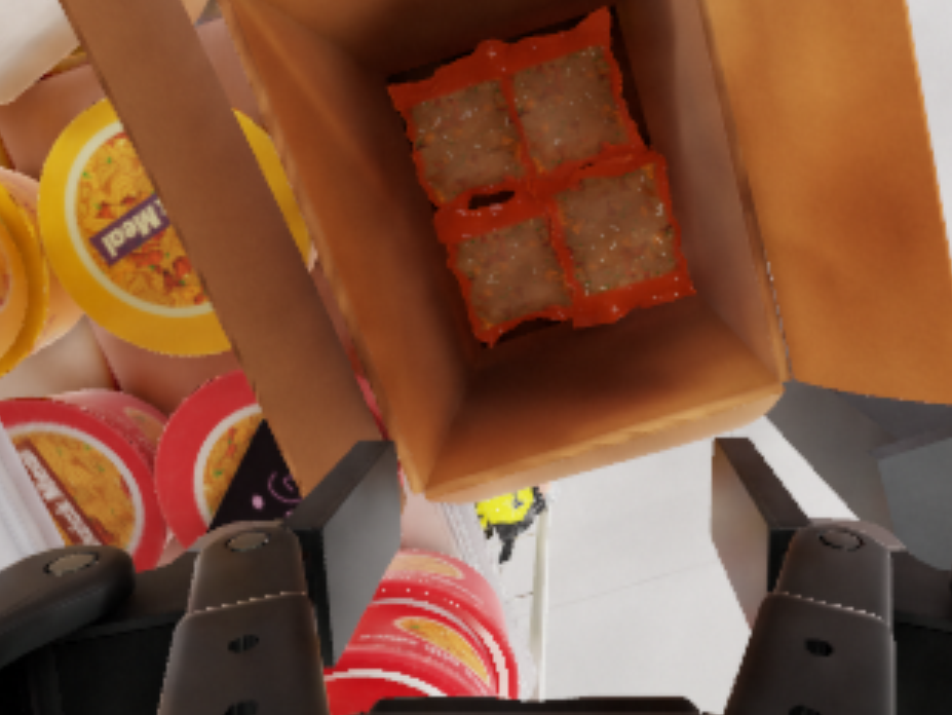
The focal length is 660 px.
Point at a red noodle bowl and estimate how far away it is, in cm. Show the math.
Position in the image: (207, 448)
Endpoints: (163, 434), (237, 471)
Size in pixels = √((237 − 163)² + (471 − 434)²) = 83 px
Physical size ≈ 5.1 cm
Distance from the camera = focal length × physical size / size in pixels = 660 × 5.1 / 83 = 40.6 cm
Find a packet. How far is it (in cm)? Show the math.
Position in the image: (574, 97)
Endpoints: (518, 116), (622, 83)
Size in pixels = √((622 − 518)² + (116 − 83)²) = 109 px
Physical size ≈ 11.0 cm
Distance from the camera = focal length × physical size / size in pixels = 660 × 11.0 / 109 = 66.6 cm
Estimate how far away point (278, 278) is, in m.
0.303
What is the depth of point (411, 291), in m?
0.515
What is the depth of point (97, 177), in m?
0.395
